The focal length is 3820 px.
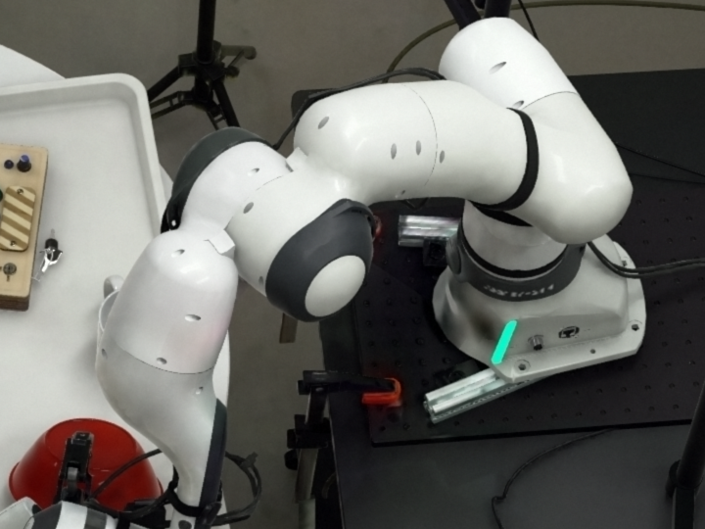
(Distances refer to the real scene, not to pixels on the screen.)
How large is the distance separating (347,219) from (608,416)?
23.68 inches

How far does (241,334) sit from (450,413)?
1064mm

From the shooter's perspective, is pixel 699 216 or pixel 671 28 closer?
pixel 699 216

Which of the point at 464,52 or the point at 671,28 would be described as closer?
the point at 464,52

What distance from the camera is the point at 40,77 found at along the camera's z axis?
4325mm

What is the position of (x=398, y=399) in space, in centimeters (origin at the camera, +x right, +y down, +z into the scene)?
(4.8, 14.1, 399.8)

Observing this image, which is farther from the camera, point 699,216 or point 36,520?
point 699,216

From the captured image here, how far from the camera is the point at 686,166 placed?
13.743ft

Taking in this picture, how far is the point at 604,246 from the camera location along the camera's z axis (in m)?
3.994

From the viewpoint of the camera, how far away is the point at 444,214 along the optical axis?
412.2cm

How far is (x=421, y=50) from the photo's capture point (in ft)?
17.292

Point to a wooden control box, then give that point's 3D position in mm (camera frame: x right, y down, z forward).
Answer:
(1, 194), at (-386, -77, 4198)

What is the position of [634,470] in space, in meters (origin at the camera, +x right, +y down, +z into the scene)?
(0.295, 0.215, 3.985)

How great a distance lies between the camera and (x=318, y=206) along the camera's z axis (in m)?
3.510

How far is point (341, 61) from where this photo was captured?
5252 mm

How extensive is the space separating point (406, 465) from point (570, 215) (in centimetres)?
42.2

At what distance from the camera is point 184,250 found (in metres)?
3.510

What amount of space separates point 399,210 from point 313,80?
113.2 centimetres
